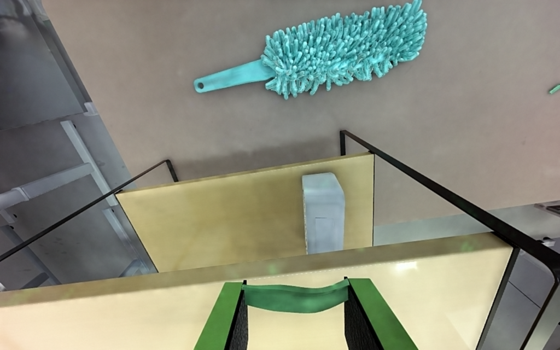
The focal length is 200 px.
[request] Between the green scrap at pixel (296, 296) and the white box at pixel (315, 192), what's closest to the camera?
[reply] green scrap
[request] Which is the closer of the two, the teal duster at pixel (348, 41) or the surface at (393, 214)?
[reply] teal duster at pixel (348, 41)
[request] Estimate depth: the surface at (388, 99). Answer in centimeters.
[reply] 39.6
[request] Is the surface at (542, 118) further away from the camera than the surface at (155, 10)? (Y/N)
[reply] Y
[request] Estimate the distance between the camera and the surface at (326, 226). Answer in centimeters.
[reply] 23.4
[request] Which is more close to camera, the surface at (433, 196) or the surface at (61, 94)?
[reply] surface at (433, 196)
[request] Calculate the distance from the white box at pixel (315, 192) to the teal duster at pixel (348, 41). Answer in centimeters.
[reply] 25.5
